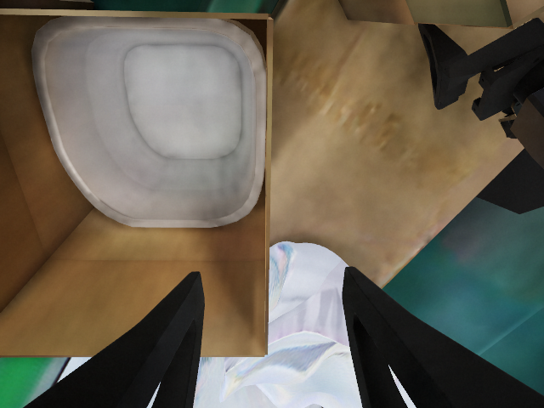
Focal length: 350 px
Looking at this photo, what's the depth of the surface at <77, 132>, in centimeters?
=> 30.1 centimeters.
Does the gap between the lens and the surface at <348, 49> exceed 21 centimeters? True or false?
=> True
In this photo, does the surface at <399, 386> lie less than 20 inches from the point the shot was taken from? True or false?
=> True
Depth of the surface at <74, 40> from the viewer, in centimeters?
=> Close to 27.0 centimeters.
